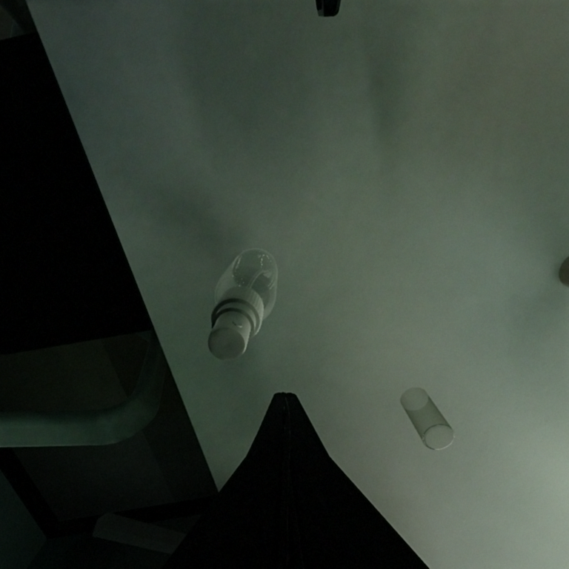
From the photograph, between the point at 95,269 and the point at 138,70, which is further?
the point at 95,269

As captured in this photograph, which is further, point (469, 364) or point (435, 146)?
point (469, 364)

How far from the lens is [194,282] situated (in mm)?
212

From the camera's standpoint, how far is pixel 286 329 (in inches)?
8.81

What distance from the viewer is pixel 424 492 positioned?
0.275m

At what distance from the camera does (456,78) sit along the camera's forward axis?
6.85 inches

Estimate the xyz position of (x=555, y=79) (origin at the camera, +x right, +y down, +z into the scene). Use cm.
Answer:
(16.5, -12.5, 17.4)

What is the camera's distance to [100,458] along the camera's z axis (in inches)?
47.65

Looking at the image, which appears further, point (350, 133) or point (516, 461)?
point (516, 461)

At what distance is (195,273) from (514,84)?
239mm

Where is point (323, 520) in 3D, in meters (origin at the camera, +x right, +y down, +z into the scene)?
(0.006, 0.035, 0.042)

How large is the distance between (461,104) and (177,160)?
18.4 centimetres

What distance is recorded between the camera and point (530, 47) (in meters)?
0.169

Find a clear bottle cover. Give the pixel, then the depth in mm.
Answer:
(413,403), 226 mm

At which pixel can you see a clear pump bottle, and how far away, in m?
(251, 300), 0.120 m

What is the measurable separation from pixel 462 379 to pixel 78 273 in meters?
0.556

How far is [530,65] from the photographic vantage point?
17.2 cm

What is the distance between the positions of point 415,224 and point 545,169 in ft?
0.293

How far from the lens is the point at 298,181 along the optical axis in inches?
7.54
